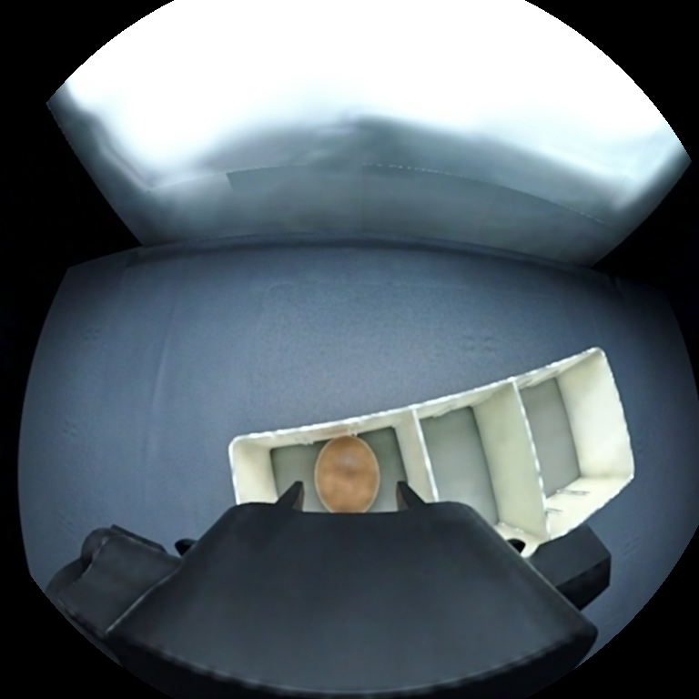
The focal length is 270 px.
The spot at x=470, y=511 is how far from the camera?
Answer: About 3.3 centimetres.
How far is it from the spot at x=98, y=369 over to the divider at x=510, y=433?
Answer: About 42.1 centimetres.
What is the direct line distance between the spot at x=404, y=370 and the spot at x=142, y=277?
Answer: About 34.4 centimetres.
